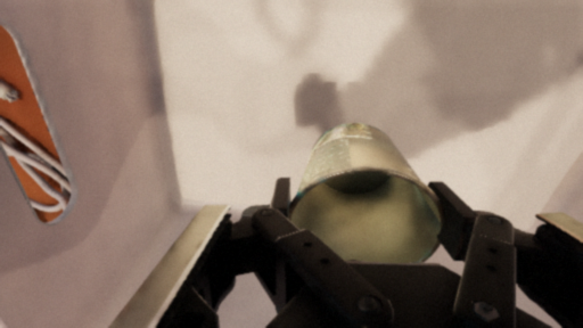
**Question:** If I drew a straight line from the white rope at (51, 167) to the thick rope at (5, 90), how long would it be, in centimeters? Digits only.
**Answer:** 7.7

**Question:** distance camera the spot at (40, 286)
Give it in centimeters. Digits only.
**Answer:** 16.3

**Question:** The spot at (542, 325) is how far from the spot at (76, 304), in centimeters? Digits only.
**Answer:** 22.8

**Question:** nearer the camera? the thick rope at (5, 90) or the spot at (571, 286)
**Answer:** spot at (571, 286)

